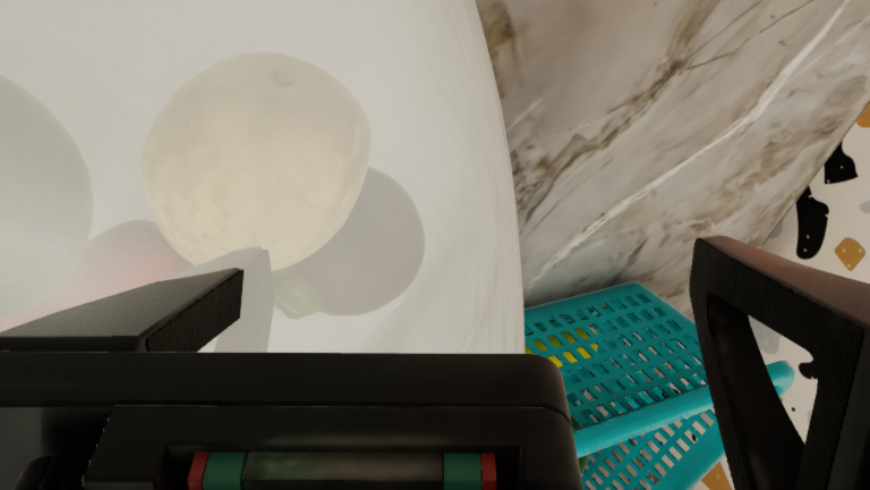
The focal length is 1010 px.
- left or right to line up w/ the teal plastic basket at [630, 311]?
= right
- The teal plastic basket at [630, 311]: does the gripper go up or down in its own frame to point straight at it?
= down
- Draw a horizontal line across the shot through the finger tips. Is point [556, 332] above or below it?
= below
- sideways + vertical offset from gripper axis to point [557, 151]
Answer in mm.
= right 49, down 98
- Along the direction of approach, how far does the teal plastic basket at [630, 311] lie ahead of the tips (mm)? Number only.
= 342
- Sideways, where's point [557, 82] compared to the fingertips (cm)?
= right 4.4
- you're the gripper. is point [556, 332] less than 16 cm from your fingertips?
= no
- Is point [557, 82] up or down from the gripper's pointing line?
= down
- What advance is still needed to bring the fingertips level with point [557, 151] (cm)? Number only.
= 27.3
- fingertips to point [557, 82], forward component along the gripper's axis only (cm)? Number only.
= 24.8
